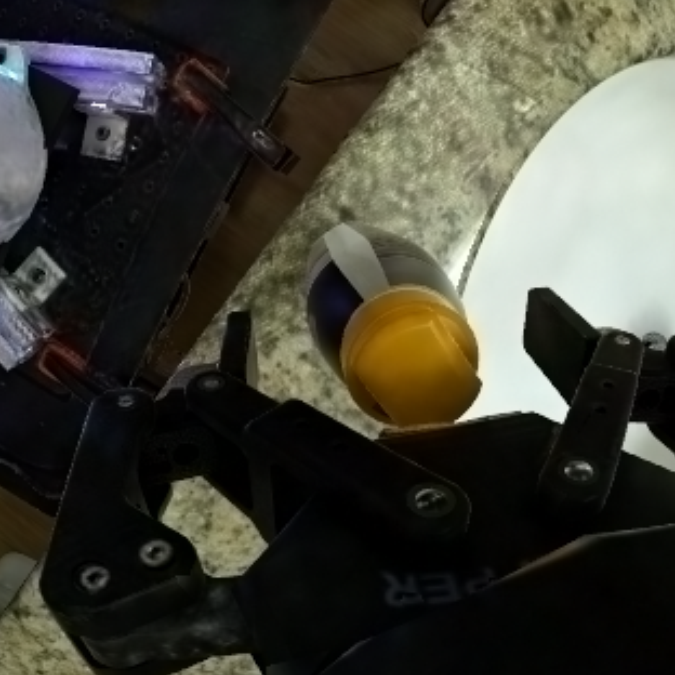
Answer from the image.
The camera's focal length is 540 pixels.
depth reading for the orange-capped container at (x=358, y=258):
16.4 centimetres
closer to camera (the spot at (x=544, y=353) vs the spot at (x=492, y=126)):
The spot at (x=544, y=353)
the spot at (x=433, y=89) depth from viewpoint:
28.7 centimetres
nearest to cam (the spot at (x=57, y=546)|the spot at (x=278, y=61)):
The spot at (x=57, y=546)
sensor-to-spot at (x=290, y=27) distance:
37.4 centimetres
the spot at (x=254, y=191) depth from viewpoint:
109.9 centimetres
